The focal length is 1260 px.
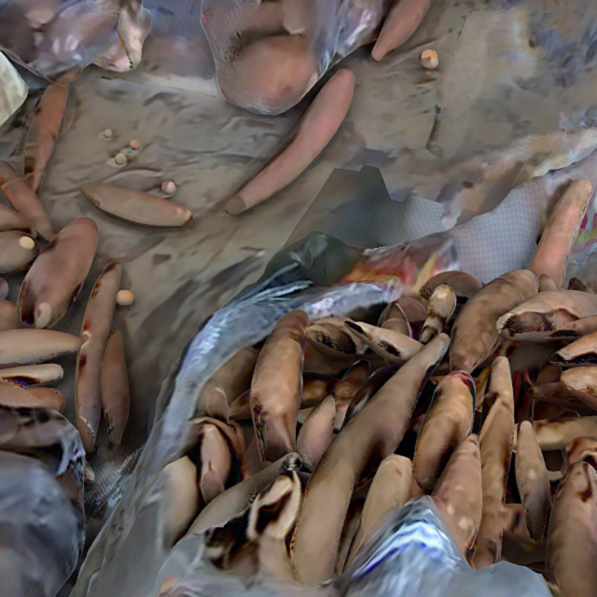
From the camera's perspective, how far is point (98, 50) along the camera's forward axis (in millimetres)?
1119

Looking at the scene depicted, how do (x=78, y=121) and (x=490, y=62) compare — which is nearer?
(x=490, y=62)

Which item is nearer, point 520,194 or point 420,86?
point 520,194

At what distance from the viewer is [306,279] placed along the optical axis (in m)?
0.816

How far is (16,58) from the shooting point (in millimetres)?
1155

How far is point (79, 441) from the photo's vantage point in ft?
2.918

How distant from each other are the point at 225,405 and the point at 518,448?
188 mm

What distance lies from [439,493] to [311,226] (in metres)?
0.406

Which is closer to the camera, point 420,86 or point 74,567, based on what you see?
point 74,567

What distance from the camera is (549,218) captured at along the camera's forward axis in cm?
81.2

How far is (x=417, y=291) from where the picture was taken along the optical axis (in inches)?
31.87

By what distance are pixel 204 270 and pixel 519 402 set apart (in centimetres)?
34.6

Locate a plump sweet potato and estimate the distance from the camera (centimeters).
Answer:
(37,302), 95.9 centimeters

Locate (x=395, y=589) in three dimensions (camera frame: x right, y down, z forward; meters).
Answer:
(0.041, 0.125, 0.541)

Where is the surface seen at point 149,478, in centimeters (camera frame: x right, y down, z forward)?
(-8.2, 9.9, 69.6)

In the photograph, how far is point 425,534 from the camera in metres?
0.547

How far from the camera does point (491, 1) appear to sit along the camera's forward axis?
104.1cm

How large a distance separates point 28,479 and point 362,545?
13.68 inches
